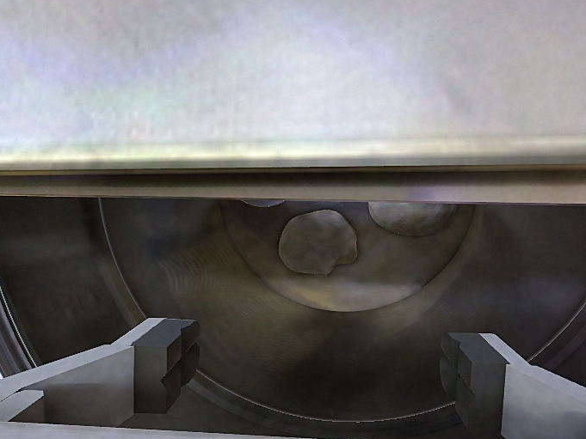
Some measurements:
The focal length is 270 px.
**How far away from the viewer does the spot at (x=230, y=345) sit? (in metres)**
Somewhere near 0.311 m.

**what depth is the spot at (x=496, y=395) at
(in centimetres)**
The depth is 6.3 cm.

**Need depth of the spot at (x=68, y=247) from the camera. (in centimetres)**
The spot at (x=68, y=247) sits about 25.3 cm away.

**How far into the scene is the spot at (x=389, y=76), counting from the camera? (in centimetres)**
Estimated at 8.9 cm.

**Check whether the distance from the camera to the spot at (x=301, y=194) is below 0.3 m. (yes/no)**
Yes.

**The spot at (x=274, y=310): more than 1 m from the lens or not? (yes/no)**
No.

